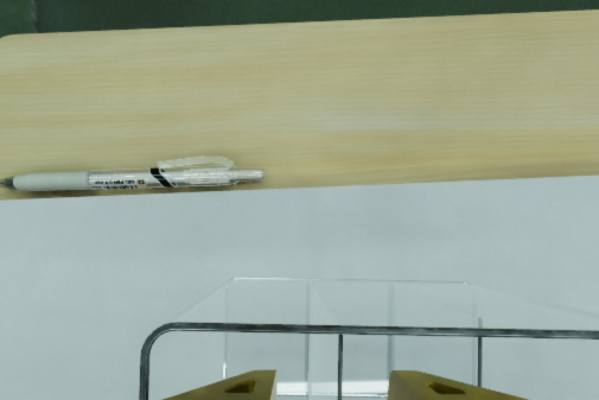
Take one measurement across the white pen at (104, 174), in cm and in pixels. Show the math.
True span ≈ 14.1 cm
Opposite edges: (4, 178), (265, 168)
Apparent span = √((265 - 4)² + (178 - 168)²) = 261 px
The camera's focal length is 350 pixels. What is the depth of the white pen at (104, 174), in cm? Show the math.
Depth = focal length × true span / apparent span = 350 × 14.1 / 261 = 18.9 cm
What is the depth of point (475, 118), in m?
0.200
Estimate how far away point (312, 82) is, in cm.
20.0
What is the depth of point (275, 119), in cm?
20.0
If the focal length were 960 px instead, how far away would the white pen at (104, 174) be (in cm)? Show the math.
Depth = focal length × true span / apparent span = 960 × 14.1 / 261 = 51.9 cm
